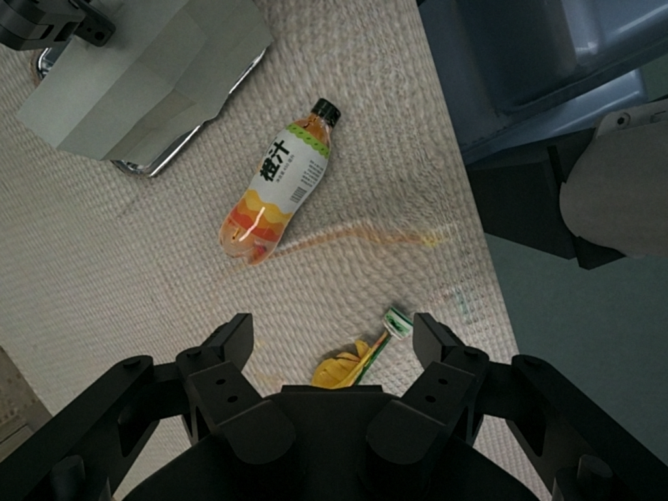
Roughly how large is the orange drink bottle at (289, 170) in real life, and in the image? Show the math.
Actual size ≈ 18.2 cm
Endpoints: (238, 258), (320, 118)
Size in the image = √((320 - 238)² + (258 - 118)²) = 162 px
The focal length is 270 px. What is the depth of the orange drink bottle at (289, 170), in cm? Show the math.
Depth = focal length × actual size / size in the image = 270 × 18.2 / 162 = 30.3 cm
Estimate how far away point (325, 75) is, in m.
0.327
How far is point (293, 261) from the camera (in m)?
0.382
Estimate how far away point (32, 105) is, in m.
0.224
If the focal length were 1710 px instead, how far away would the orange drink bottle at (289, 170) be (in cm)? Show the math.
Depth = focal length × actual size / size in the image = 1710 × 18.2 / 162 = 192.1 cm
